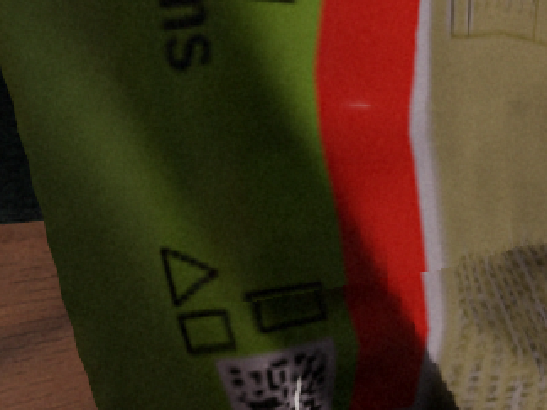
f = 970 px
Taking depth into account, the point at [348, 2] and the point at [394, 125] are 0.4 inches apart.
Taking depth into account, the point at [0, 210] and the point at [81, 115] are 2.4 inches apart.
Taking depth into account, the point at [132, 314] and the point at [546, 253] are 1.9 inches apart.
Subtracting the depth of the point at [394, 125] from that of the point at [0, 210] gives 2.2 inches.
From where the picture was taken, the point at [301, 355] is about 3.3 inches away.
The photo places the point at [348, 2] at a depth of 3.2 inches.
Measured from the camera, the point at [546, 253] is 4.3 inches away.
